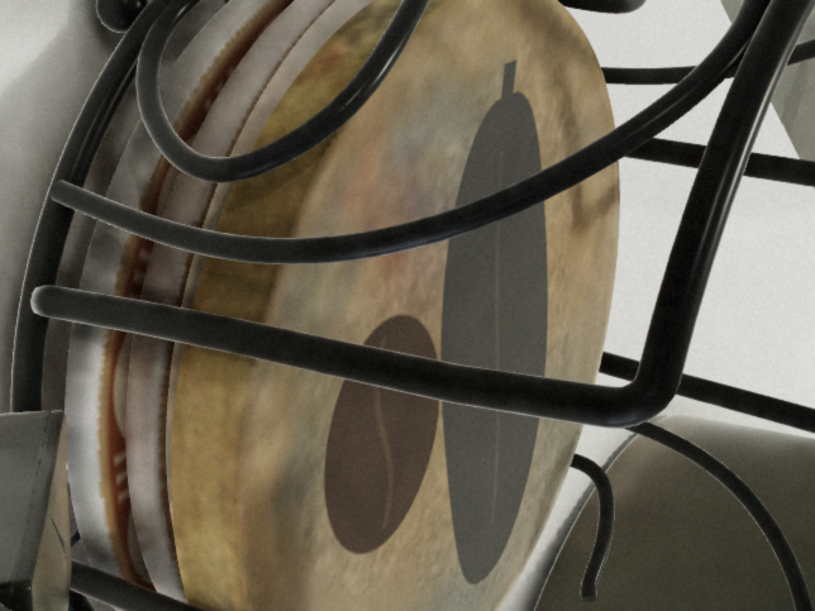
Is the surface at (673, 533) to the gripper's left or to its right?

Right

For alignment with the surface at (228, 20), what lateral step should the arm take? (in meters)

Left by 0.024 meters

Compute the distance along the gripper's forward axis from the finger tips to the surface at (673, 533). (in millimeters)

137 millimeters

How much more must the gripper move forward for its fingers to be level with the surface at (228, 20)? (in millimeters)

24 millimeters

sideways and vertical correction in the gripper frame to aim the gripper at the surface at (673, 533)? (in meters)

Right by 0.084 meters, down by 0.091 meters

